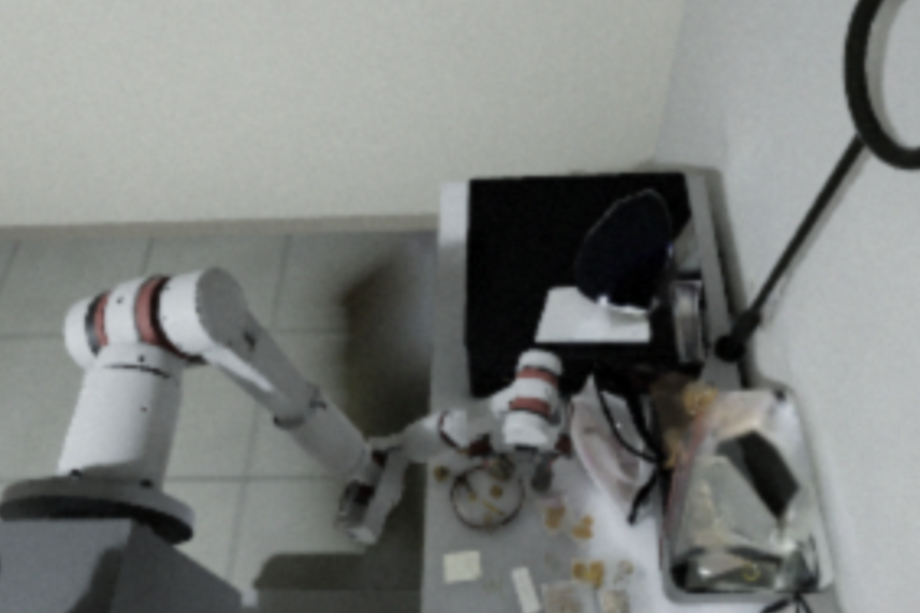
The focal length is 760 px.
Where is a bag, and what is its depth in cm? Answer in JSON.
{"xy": [751, 582], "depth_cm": 93.6}
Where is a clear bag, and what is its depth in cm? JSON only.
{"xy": [706, 510], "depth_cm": 96.9}
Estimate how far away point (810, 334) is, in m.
1.025
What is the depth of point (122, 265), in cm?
242.9
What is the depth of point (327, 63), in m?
1.890
